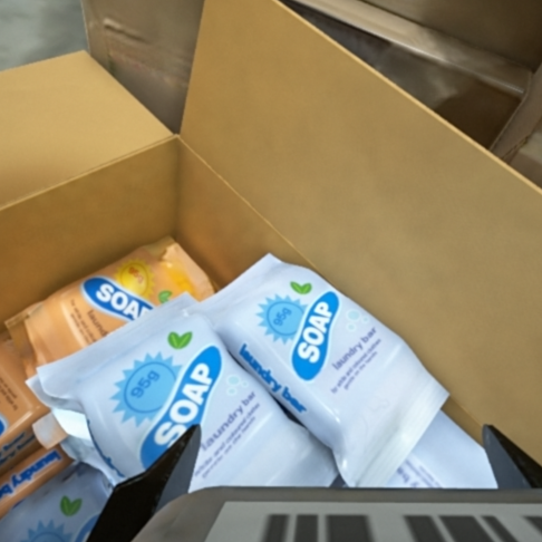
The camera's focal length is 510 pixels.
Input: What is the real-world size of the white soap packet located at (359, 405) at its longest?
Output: Around 14.3 cm.
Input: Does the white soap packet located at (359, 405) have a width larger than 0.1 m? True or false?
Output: False.
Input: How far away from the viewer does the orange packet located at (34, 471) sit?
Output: Around 36.0 cm.
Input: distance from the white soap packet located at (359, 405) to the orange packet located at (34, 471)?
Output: Around 26.0 cm.
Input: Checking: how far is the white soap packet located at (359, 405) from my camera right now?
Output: Around 25.7 cm.
